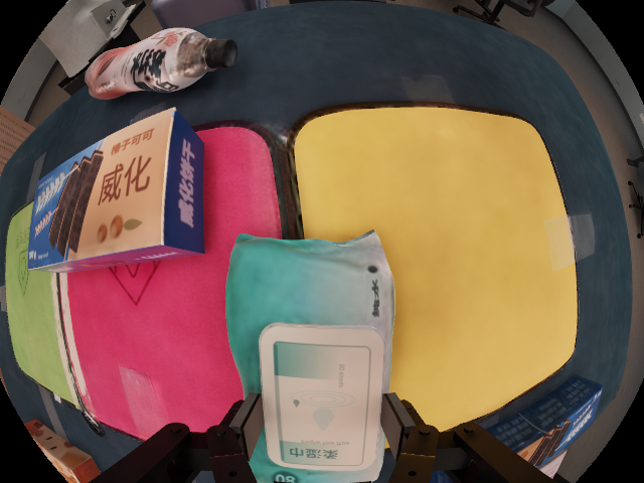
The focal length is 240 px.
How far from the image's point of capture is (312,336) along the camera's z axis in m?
0.115

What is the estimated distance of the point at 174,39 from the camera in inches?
4.94

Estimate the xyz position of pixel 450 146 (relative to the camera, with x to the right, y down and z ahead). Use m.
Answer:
(0.108, -0.080, 0.173)

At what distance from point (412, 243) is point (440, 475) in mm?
207

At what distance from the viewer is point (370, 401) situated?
11.0cm

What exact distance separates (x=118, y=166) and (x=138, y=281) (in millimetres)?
95

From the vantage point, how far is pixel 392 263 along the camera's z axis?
6.28 inches

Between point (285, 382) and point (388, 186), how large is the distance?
0.144 metres

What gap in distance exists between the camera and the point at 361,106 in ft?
0.581

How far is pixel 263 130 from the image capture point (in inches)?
6.85

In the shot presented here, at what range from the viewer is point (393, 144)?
17.2 cm

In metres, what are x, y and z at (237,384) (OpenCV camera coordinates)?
(-0.061, 0.105, 0.147)

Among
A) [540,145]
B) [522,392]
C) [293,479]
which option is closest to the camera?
[293,479]

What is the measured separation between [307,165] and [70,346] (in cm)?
32.4

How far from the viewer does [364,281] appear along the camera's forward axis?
0.123 metres

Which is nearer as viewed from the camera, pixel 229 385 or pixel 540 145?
pixel 229 385

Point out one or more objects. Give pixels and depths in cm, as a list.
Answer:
- small blue cookie box (514, 433): 11.4 cm
- green cloth (52, 281): 15.5 cm

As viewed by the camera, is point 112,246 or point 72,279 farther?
point 72,279
